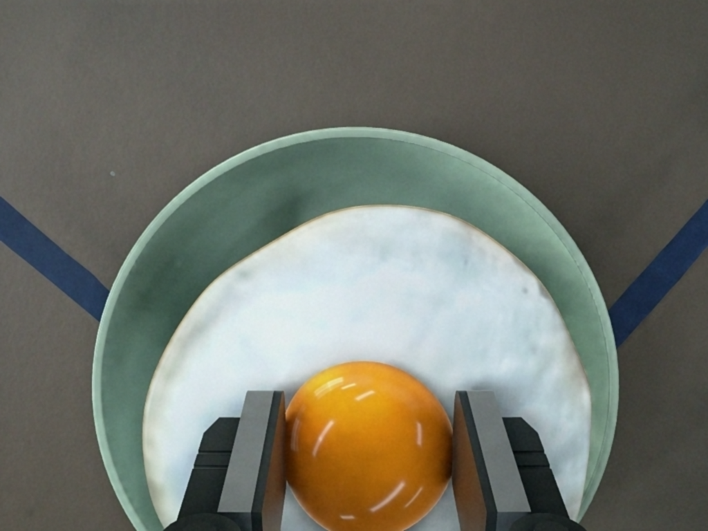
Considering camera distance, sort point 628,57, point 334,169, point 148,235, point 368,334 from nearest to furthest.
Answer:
1. point 368,334
2. point 148,235
3. point 334,169
4. point 628,57

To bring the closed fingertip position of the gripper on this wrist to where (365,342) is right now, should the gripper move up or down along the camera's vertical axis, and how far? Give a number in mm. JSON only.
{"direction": "up", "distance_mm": 19}

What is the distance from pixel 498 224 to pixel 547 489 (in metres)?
0.088

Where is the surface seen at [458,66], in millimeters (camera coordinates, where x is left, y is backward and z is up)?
(-30, -236, 57)

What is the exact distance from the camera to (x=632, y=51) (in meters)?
0.235

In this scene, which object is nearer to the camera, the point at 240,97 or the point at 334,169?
the point at 334,169

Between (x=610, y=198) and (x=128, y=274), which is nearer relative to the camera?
(x=128, y=274)

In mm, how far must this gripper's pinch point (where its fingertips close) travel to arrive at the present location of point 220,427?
28

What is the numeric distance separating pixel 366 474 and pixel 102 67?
5.81 inches

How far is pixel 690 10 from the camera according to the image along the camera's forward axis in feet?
0.768

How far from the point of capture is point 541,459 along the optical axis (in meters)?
0.139

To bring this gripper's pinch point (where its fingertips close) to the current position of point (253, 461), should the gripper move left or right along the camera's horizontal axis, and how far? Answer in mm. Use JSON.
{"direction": "left", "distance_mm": 19}

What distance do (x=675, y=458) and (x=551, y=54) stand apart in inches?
4.95

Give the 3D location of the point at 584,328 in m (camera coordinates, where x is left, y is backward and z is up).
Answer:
(-0.054, -0.193, -0.015)

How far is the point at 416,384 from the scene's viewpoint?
6.26 inches

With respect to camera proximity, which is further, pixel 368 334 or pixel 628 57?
pixel 628 57

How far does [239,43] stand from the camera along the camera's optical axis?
235 millimetres

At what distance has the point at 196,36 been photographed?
0.771 feet

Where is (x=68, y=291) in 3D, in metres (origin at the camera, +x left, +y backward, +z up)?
(0.084, -0.241, -0.008)

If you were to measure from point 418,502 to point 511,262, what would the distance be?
0.050 meters

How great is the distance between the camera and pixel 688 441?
245 millimetres

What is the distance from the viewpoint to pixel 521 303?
0.530ft

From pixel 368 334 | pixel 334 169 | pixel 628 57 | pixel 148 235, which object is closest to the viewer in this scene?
pixel 368 334

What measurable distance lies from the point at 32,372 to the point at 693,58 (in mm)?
215

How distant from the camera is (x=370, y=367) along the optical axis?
0.158 metres

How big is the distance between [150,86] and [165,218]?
0.071 m

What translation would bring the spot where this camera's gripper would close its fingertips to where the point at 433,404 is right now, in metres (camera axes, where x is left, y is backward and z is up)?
(-0.013, -0.005, 0.008)
